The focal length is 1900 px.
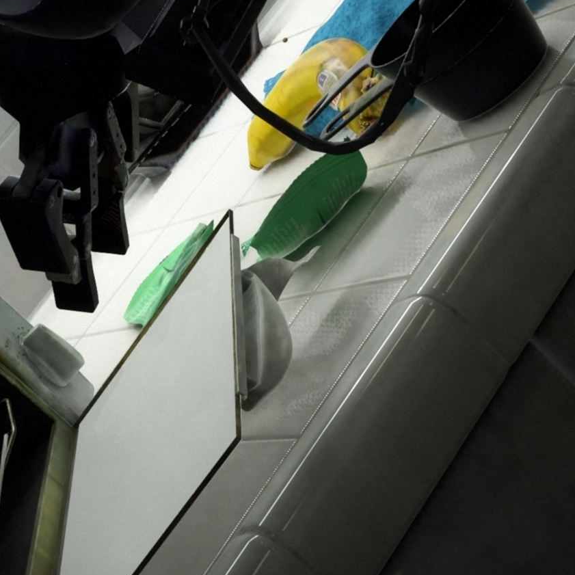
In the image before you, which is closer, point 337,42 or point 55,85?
point 55,85

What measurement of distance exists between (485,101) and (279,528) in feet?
1.017

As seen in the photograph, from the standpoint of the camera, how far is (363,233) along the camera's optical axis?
3.692 ft

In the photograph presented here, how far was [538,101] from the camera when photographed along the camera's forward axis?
1066mm

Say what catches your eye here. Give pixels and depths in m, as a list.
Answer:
- smaller measuring cup (524, 50): 1.094 m
- green wrapper (310, 206): 1.161 m

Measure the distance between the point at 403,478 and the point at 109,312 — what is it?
18.97 inches

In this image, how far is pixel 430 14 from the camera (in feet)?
2.207

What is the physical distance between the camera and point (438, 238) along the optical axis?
3.398ft

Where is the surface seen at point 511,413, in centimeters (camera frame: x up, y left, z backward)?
(-6.7, -11.9, -100.9)

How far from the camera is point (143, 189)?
5.180 ft

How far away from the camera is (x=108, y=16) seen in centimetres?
73.5

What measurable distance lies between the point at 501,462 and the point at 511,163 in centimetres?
16.2

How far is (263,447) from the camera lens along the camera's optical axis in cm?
100.7

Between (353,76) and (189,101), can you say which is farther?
(353,76)

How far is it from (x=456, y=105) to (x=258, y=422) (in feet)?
0.743

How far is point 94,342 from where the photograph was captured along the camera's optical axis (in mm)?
1371

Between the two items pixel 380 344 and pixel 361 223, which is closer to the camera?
pixel 380 344

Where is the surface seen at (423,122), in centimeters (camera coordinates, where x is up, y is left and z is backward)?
(10.3, -8.5, -118.6)
